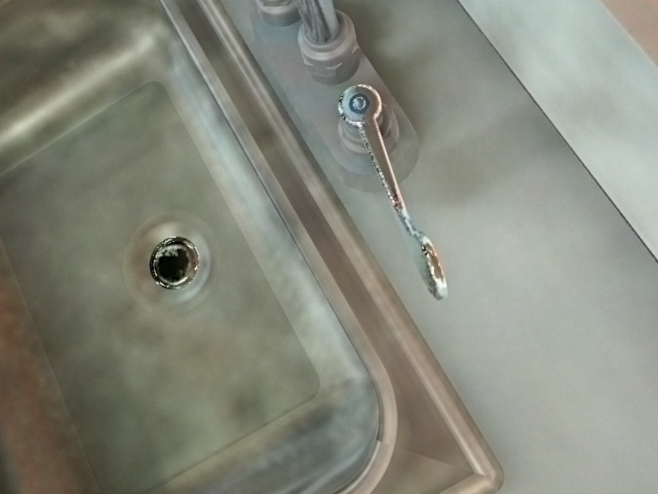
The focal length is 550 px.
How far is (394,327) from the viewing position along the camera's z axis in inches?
11.93

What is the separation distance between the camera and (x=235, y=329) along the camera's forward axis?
438mm

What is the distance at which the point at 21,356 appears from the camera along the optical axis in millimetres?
460

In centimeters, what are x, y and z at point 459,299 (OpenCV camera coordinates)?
(7.1, 2.9, 30.4)

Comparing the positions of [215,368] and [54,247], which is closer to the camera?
[215,368]

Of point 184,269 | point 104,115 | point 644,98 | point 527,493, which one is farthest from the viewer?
point 104,115

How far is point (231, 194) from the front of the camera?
458 mm

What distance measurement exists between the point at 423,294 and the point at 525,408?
78 mm

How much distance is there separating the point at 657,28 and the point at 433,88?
134mm

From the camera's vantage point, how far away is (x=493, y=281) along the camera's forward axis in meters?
0.303

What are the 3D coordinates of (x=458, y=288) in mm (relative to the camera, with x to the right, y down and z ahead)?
(71, 23, 305)

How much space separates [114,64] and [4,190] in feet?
0.514

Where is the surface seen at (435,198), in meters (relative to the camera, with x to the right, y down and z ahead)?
(0.061, -0.028, 0.316)

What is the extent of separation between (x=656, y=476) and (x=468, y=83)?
228 millimetres

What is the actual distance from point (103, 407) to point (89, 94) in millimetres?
279

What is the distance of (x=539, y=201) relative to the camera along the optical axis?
0.306 meters

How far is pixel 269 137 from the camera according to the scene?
1.101 feet

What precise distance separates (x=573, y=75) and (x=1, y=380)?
1.541 ft

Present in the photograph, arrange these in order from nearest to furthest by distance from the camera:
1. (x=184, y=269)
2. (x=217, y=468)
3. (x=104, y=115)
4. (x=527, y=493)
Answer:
1. (x=527, y=493)
2. (x=217, y=468)
3. (x=184, y=269)
4. (x=104, y=115)

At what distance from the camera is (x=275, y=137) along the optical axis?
0.335m

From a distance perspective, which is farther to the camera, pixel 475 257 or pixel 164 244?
pixel 164 244

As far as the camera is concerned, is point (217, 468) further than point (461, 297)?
Yes

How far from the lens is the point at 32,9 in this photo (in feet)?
1.371
